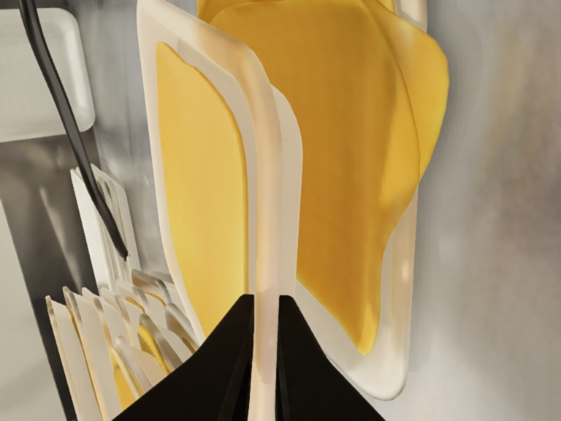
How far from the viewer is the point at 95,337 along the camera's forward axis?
0.33 m

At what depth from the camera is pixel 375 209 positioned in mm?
125

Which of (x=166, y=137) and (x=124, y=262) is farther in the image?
(x=124, y=262)

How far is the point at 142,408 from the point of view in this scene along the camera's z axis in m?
0.06

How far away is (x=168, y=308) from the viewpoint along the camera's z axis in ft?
0.86

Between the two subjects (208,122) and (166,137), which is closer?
(208,122)

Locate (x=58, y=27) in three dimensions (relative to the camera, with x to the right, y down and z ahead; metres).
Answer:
(-0.255, -0.210, 0.538)

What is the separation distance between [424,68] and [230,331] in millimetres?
69

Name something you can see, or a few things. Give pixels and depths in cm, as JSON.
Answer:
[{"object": "cheese tray", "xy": [58, 313], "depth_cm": 32.9}]

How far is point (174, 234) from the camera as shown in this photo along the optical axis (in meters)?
0.21

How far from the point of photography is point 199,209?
17.3cm

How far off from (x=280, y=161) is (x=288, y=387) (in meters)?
0.04

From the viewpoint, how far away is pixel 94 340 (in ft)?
1.06

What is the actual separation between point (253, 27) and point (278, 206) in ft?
0.33

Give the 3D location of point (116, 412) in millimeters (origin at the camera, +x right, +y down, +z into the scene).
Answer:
(-115, 141, 327)

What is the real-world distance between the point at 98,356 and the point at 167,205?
0.17 metres

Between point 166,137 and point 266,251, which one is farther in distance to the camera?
point 166,137

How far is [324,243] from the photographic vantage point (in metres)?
0.17
